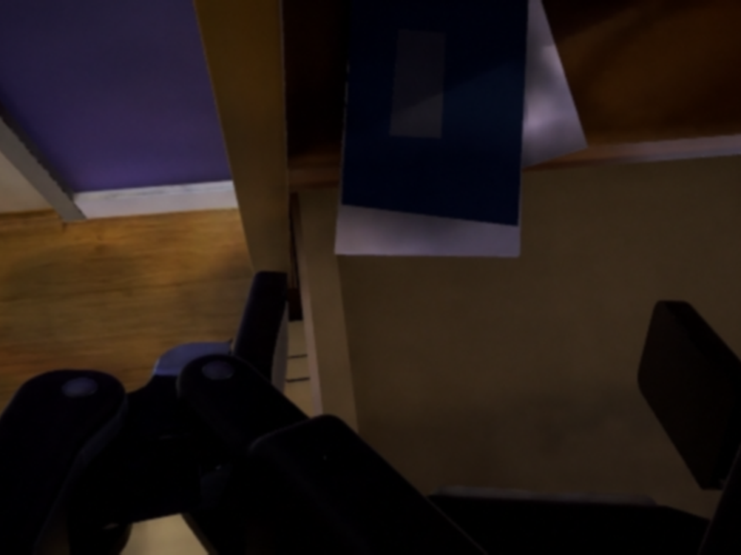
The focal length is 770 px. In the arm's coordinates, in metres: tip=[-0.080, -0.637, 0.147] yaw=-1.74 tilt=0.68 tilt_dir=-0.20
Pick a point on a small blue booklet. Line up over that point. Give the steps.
Small blue booklet: pixel (450, 181)
Where the gripper would land: (385, 384)
Gap right in the picture ≈ 0.003 m
Gap up in the picture ≈ 0.044 m
Picture right, in the arm's axes = (cos(yaw), sin(yaw)) = (cos(-1.74), sin(-1.74)) = (-0.168, -0.986)
Picture up, in the arm's axes = (-sin(yaw), cos(yaw)) = (0.986, -0.168)
Move = gap right · picture right + gap up · picture up = 0.003 · (-0.168, -0.986) + 0.044 · (0.986, -0.168) = (0.043, -0.010) m
Target = tip + move = (-0.080, -0.637) + (0.043, -0.010) = (-0.037, -0.647) m
Length of the move = √(0.043² + (-0.010)²) = 0.044 m
Lined up before moving (within 0.02 m)? 0.044 ≥ 0.02, so no
